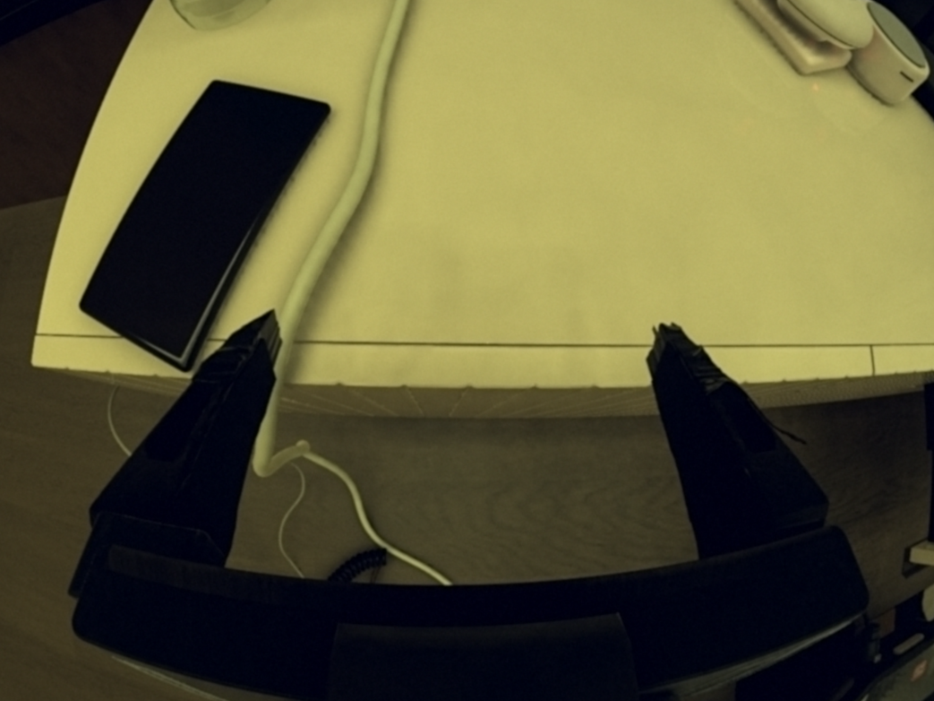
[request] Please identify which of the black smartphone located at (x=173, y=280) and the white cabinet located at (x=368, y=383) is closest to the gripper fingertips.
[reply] white cabinet
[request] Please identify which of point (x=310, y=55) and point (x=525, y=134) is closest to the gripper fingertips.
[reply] point (x=525, y=134)
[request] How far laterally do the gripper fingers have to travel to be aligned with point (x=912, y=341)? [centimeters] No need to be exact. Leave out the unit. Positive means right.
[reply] 28
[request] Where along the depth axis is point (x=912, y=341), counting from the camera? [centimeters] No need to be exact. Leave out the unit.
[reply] 17
